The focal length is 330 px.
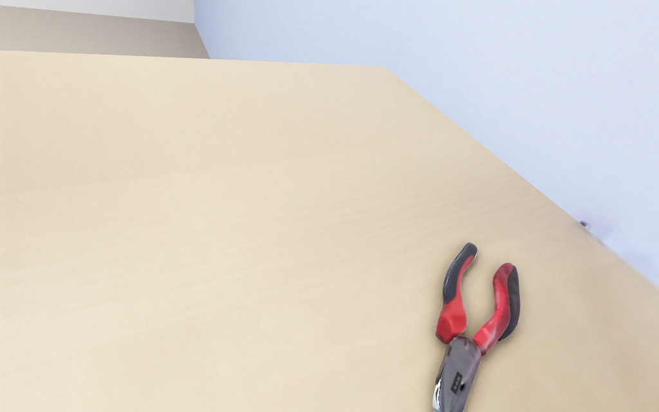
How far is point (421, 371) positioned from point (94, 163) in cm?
29.6

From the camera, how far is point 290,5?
1045 millimetres

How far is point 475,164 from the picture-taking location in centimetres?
43.8

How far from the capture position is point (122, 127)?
1.055 ft

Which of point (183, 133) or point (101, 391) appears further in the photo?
point (183, 133)

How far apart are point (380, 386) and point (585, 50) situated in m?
0.407

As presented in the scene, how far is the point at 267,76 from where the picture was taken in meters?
0.494

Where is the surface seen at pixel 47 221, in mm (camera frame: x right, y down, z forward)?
(-191, 11, 226)

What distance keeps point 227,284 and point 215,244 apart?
1.40 inches

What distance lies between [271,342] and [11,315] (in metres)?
0.139

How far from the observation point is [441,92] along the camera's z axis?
54.7cm

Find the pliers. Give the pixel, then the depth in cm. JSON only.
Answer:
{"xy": [502, 321], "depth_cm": 23.8}

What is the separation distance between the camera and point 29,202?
0.767ft

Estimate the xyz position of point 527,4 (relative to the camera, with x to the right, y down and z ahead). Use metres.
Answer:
(0.244, -0.249, 0.412)

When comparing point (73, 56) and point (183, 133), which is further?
point (73, 56)

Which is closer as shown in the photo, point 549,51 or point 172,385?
point 172,385

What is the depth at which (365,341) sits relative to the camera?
214mm

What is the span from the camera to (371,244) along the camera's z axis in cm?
28.1
